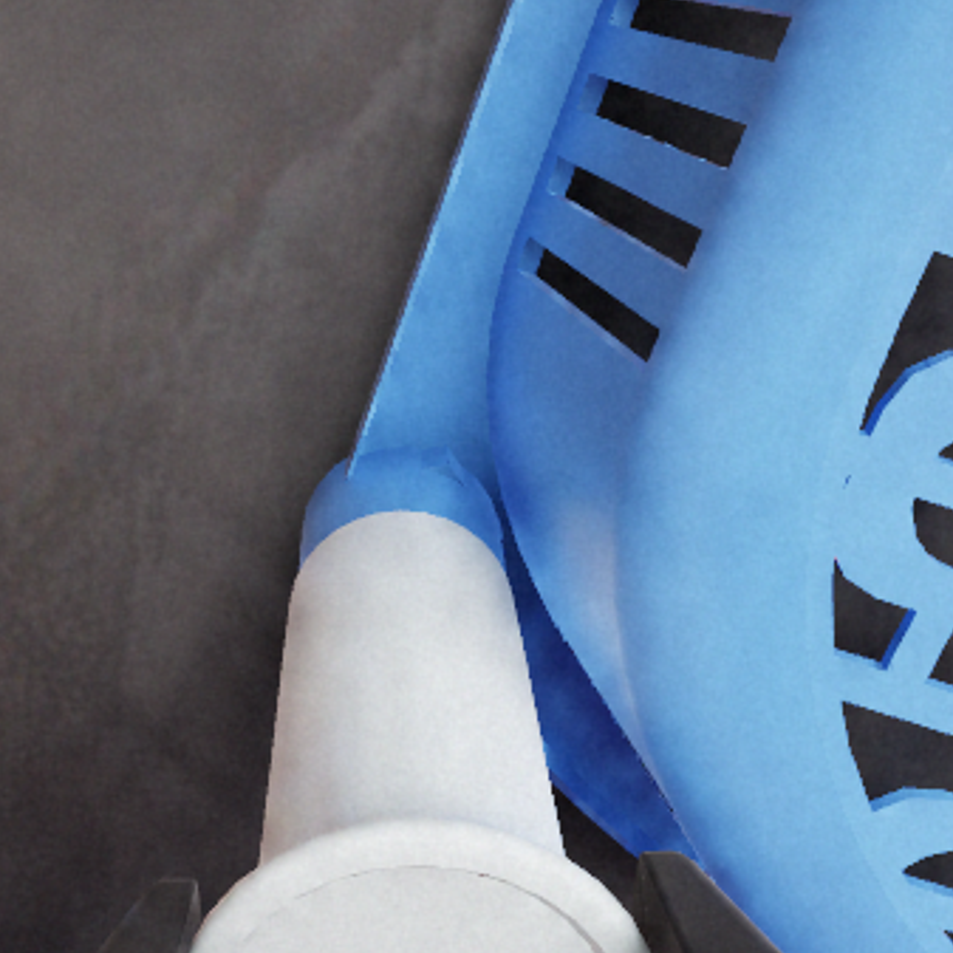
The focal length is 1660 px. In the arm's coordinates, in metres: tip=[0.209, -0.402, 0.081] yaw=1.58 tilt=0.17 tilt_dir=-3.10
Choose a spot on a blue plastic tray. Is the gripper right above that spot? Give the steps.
Blue plastic tray: pixel (886, 77)
Going straight down, the gripper lands at: (402, 532)
Gap right in the image ≈ 0.030 m
Gap up in the image ≈ 0.054 m
Image right, in the arm's axes = (cos(yaw), sin(yaw)) = (cos(1.58), sin(1.58)) = (-0.009, 1.000)
Image up, in the arm's axes = (-sin(yaw), cos(yaw)) = (-1.000, -0.009)
Move = gap right · image right + gap up · image up = 0.030 · (-0.009, 1.000) + 0.054 · (-1.000, -0.009) = (-0.054, 0.030) m
New position = tip + move = (0.209, -0.402) + (-0.054, 0.030) = (0.155, -0.372) m
Distance to move = √((-0.054)² + 0.030²) = 0.062 m
Lined up (within 0.02 m)? 0.062 ≥ 0.02, so no
